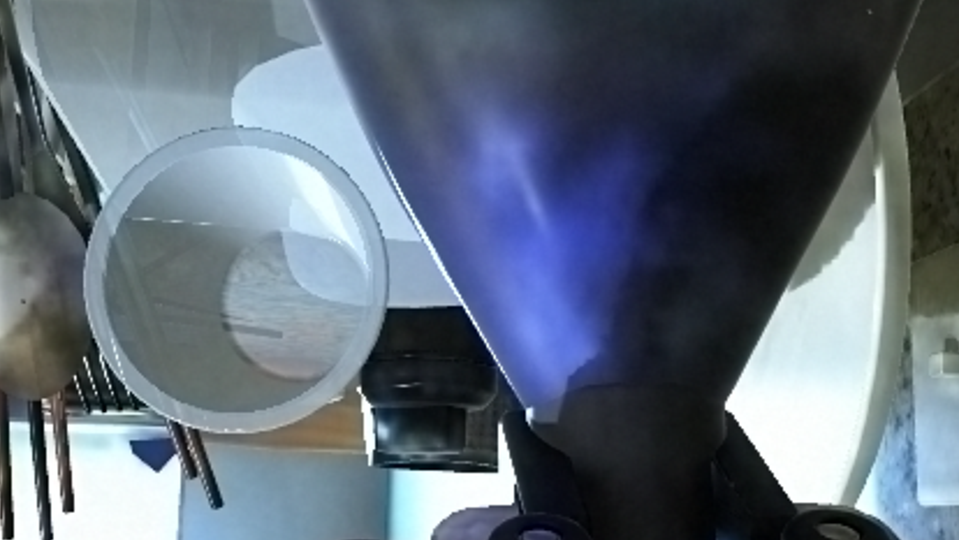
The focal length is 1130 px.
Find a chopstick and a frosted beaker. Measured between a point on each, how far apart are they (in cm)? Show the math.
Chopstick: at (3, 492), depth ~ 44.0 cm
Frosted beaker: at (230, 265), depth ~ 37.0 cm
Gap in the image plane ~ 13.0 cm
Depth gap = 44.0 - 37.0 = 7.0 cm
Straight-line distance = sqrt(gap in the image plane**2 + depth gap**2) = sqrt(13.0**2 + 7.0**2) = 14.8 cm
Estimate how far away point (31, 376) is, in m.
0.350
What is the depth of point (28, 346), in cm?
34.5
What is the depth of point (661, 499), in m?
0.146
